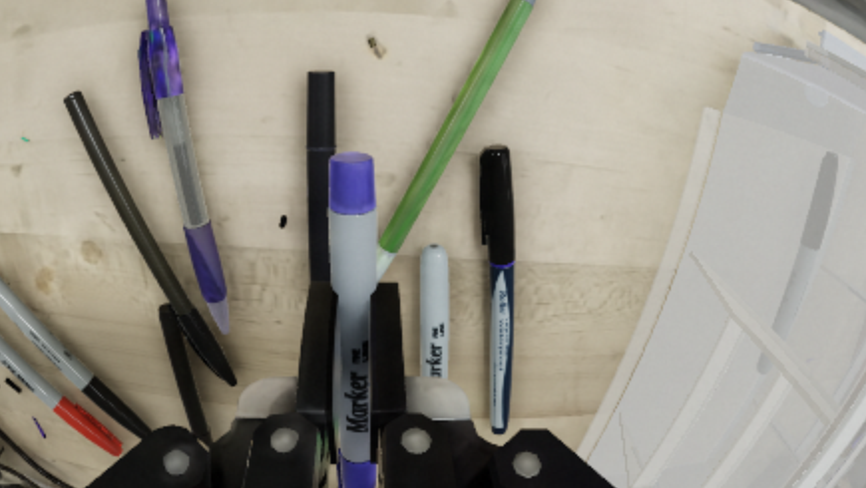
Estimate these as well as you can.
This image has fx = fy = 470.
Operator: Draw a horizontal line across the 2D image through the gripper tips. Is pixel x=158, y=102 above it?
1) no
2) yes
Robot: 2
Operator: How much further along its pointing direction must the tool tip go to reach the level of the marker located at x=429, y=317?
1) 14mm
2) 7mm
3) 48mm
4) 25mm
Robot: 3
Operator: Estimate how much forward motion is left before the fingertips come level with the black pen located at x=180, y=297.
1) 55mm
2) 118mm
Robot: 1
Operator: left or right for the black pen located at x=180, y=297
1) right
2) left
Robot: 2
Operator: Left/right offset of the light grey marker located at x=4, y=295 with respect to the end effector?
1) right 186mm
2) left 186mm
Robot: 2
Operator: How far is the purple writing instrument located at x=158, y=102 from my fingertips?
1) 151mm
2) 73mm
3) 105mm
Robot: 3
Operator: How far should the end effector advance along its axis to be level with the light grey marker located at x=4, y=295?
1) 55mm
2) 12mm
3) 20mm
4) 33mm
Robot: 1
